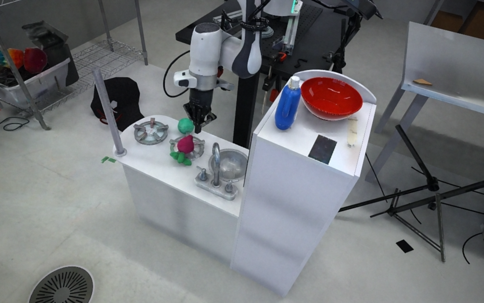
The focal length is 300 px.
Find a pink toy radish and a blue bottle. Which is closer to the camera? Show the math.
Pink toy radish: at (188, 145), depth ≈ 108.6 cm
Blue bottle: at (282, 122), depth ≈ 70.0 cm
Compare the depths: 70.0 < 108.6
Closer: blue bottle
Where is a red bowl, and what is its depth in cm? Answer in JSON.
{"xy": [342, 96], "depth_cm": 80.6}
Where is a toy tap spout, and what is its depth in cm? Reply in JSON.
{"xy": [216, 159], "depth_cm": 94.7}
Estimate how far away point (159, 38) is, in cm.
267.2
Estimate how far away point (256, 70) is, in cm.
88.4
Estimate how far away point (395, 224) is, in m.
1.53
